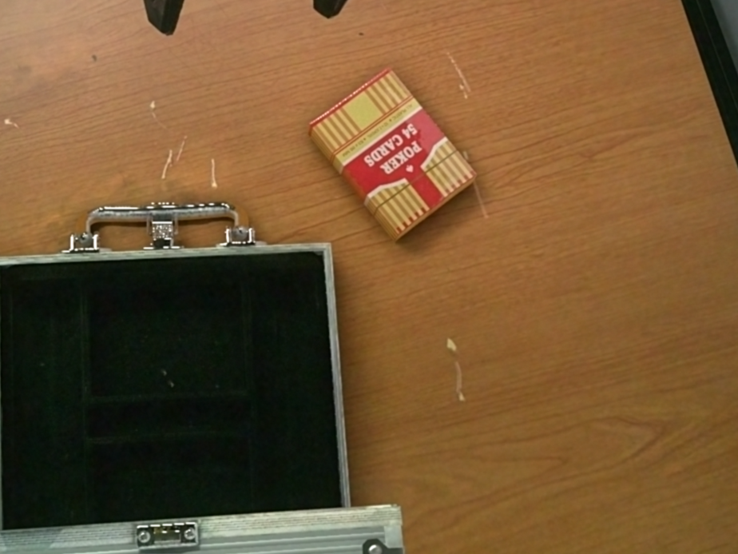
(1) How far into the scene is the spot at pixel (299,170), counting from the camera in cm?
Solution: Approximately 89.6 centimeters
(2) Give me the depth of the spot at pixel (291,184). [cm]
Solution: Approximately 89.3 centimeters
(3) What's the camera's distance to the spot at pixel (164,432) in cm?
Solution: Approximately 84.4 centimeters
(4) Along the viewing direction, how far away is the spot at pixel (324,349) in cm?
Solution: Approximately 84.7 centimeters
